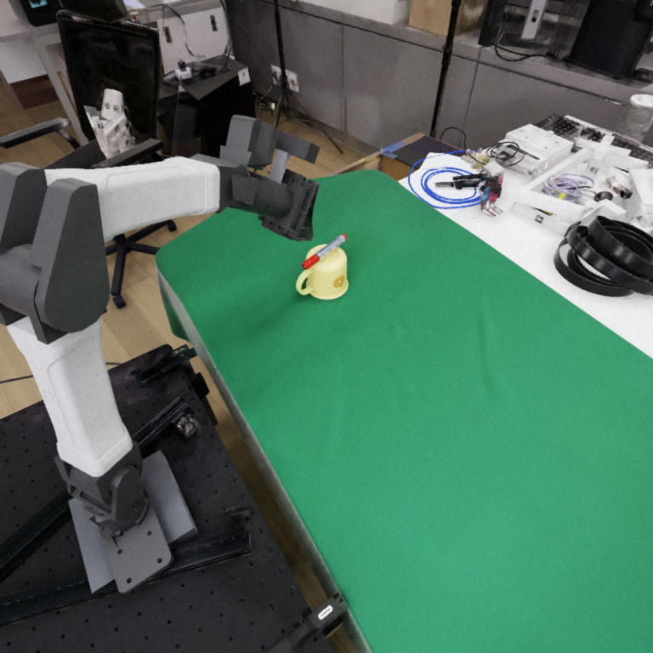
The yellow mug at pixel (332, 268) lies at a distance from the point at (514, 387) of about 41.6 cm.
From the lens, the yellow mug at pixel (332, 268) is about 85.3 cm away.
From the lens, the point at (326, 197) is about 116.4 cm away.
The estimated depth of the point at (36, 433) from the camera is 72.2 cm.
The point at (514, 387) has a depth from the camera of 75.9 cm.
